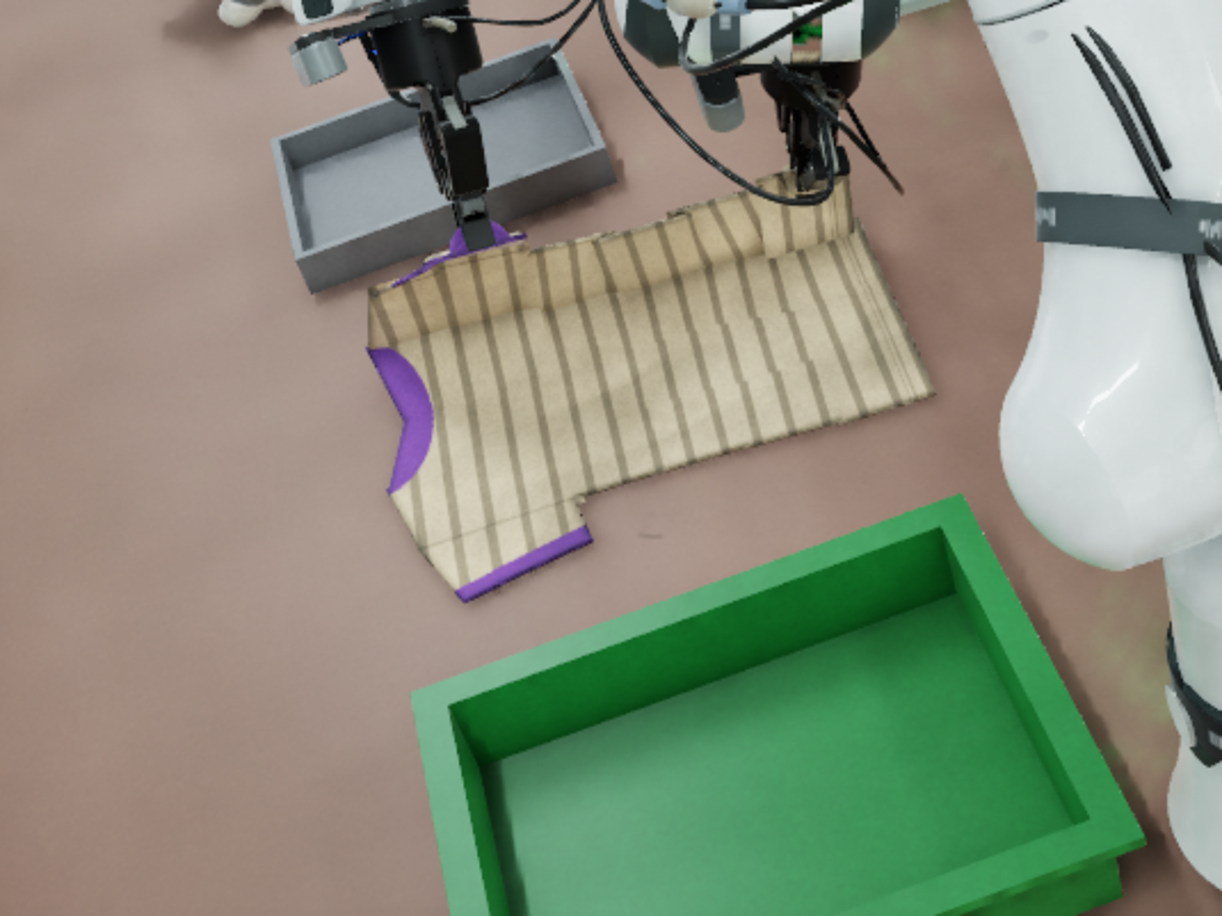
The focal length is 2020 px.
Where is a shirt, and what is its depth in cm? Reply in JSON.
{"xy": [592, 343], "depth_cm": 159.7}
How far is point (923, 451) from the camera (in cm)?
143.2
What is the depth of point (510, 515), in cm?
147.4
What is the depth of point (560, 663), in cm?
126.5
